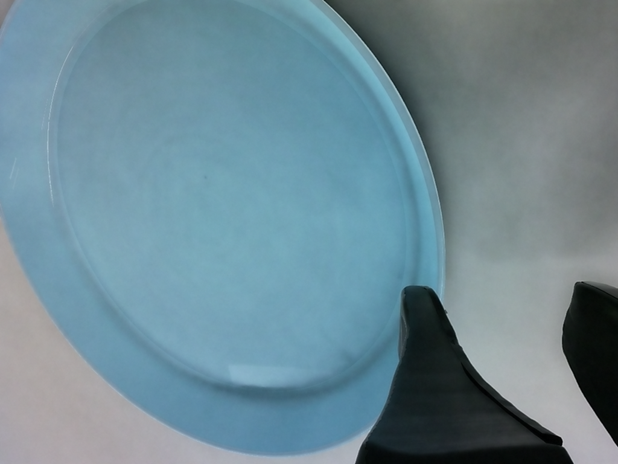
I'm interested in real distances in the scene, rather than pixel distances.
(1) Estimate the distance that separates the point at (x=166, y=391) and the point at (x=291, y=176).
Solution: Around 12.0 cm.
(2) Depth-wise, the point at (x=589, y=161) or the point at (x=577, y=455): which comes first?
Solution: The point at (x=589, y=161).
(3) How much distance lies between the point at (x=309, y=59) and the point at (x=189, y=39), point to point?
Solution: Around 4.3 cm.
